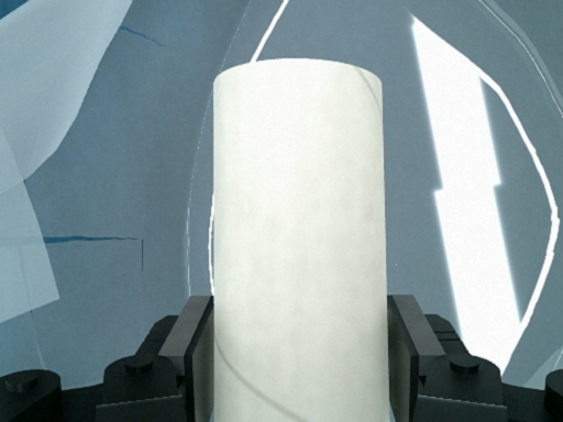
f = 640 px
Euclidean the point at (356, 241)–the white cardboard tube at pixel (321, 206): 1.1 cm
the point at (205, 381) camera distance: 13.3 cm
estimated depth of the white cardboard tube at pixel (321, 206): 12.8 cm
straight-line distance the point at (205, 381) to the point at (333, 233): 4.1 cm
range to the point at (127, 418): 8.6 cm
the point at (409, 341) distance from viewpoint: 12.4 cm
